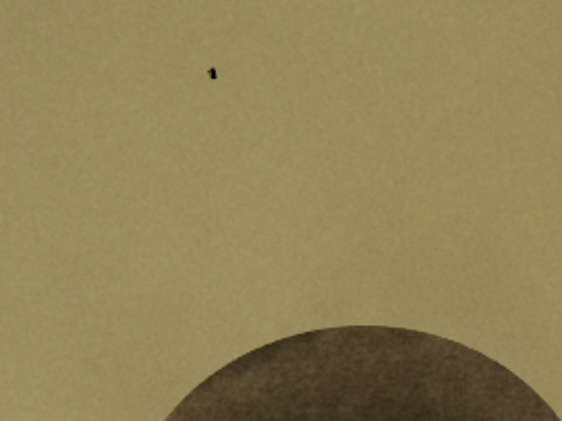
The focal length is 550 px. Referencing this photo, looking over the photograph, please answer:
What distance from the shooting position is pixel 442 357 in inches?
16.66

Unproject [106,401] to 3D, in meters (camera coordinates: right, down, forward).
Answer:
(-0.084, 0.085, 0.238)

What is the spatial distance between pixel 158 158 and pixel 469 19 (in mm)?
132

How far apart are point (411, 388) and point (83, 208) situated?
30.7 centimetres

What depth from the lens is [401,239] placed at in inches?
10.77

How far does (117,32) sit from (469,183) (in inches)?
6.18

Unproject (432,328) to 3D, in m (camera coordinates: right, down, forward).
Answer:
(0.088, 0.068, 0.308)

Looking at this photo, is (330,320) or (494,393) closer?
(330,320)

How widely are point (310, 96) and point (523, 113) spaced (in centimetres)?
8.7

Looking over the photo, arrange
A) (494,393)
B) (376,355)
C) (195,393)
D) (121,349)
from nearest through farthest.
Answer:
(121,349) < (494,393) < (376,355) < (195,393)

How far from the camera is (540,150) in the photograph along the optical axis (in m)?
0.196

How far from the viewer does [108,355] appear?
237mm

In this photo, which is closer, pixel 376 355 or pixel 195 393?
pixel 376 355

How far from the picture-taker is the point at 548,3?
0.531 ft

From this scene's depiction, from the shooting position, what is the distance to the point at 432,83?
0.698ft

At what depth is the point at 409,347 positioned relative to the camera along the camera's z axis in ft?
1.453

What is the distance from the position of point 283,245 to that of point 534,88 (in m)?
0.147

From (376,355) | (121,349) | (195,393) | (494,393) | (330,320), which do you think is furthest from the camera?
(195,393)

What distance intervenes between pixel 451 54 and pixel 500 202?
0.069 meters

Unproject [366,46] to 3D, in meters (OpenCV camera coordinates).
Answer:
(0.032, -0.066, 0.213)

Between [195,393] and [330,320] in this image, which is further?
[195,393]

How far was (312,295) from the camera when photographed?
0.308 m

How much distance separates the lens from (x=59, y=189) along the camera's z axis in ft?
0.634
